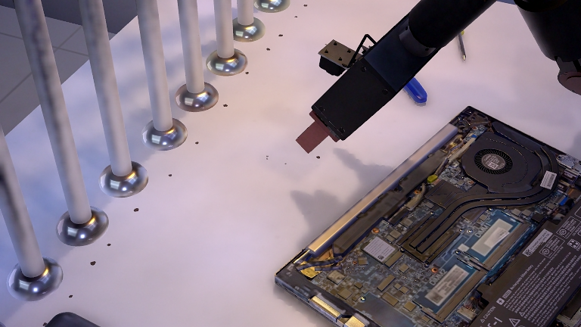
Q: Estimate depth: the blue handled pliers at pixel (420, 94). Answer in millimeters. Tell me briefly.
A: It's roughly 966 mm from the lens.
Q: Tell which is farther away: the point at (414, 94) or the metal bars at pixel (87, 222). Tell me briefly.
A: It would be the point at (414, 94).
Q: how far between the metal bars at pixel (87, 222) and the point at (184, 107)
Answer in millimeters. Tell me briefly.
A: Roughly 207 mm.
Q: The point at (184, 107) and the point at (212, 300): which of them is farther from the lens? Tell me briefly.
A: the point at (184, 107)
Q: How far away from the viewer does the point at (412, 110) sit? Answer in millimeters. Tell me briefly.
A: The camera is 961 mm from the point at (412, 110).
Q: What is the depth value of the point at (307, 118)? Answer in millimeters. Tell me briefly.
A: Around 950 mm.
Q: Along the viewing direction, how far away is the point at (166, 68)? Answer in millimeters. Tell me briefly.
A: The camera is 1021 mm from the point at (166, 68).
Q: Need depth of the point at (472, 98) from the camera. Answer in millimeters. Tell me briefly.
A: I'd say 976 mm.
